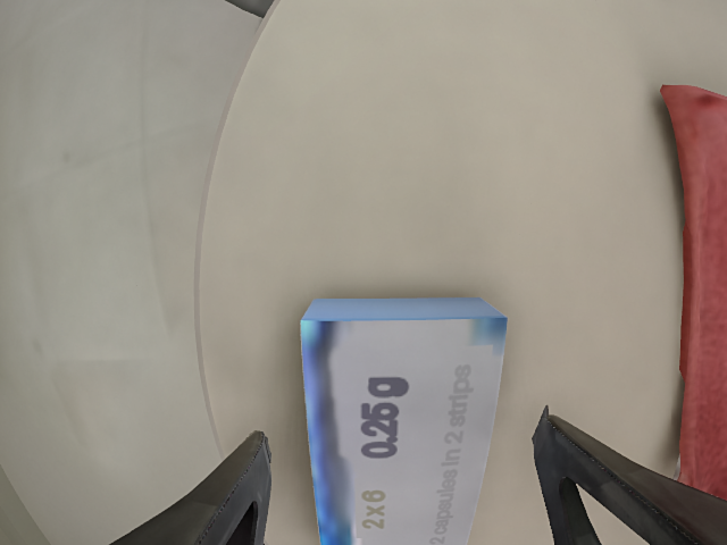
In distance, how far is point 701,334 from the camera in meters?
0.098

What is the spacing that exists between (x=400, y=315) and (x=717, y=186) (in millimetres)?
122

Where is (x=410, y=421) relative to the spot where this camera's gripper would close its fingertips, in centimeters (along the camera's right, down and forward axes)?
(-0.1, -1.0, -0.7)

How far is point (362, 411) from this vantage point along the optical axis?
0.084 m

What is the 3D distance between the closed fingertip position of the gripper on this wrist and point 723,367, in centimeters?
13.9

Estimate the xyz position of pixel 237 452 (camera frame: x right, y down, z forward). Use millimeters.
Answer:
(-30, 43, 75)

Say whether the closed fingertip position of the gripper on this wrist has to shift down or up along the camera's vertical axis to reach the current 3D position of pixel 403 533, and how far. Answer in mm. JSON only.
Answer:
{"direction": "down", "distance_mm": 33}

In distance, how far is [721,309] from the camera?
0.298ft

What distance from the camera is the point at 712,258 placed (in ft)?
0.291

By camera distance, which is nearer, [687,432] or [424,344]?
[424,344]

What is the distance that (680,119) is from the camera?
80 millimetres

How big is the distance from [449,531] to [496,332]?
69mm

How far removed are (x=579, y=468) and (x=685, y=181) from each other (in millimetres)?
103

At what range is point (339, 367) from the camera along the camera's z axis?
82mm

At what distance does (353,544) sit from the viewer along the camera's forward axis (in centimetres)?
9.2

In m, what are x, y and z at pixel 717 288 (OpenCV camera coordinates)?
(0.135, 0.006, 0.090)

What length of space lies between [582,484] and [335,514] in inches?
2.72

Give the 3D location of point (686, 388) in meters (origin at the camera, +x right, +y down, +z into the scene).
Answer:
(0.136, 0.049, 0.102)

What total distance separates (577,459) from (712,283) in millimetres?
94

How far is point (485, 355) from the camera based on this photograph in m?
0.081

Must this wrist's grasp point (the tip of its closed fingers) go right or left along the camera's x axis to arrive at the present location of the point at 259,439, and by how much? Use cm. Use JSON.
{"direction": "left", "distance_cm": 3.9}

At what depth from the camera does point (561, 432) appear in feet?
0.256

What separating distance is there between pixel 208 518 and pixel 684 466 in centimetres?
18.5
